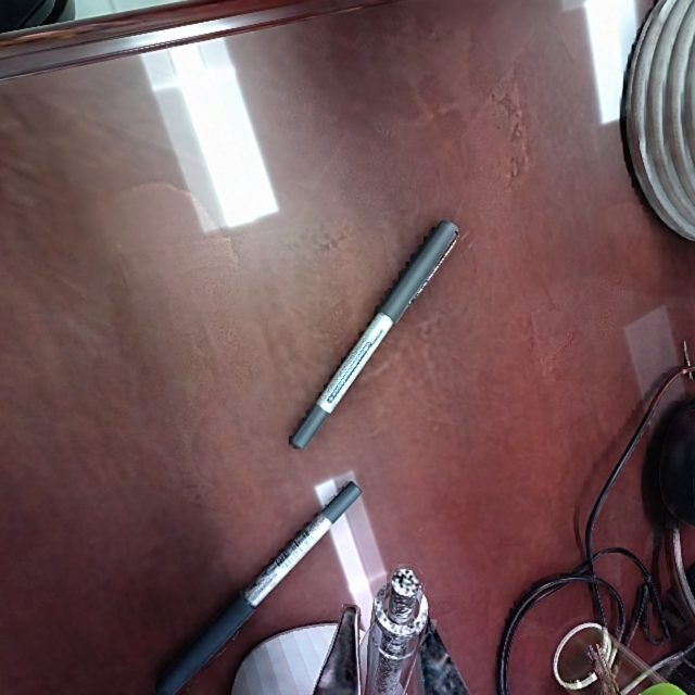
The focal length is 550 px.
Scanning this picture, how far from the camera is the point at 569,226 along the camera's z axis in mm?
314

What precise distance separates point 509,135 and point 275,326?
6.37 inches

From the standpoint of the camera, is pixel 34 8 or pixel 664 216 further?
pixel 34 8

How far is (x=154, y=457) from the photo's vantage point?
0.252m

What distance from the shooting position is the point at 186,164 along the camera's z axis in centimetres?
23.7

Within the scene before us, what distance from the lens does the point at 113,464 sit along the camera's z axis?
0.808 ft

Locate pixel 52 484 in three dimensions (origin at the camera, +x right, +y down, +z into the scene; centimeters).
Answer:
(-12.9, 6.0, 23.9)

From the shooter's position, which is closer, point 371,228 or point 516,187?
point 371,228

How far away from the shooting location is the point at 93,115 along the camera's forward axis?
0.729 ft

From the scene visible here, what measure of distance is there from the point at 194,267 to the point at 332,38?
12.3 cm

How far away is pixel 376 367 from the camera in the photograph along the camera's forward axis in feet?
0.935

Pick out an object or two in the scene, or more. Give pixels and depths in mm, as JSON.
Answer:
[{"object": "pen", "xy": [352, 492], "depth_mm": 281}, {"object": "black cable", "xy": [503, 672], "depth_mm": 347}]

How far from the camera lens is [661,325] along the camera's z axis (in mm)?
352

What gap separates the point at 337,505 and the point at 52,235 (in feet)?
0.593

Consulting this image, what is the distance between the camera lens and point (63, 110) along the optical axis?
21.8cm

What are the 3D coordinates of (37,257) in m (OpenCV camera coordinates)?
(-0.127, -0.037, 0.223)

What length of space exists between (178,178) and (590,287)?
239 millimetres

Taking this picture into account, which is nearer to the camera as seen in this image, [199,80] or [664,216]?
[199,80]
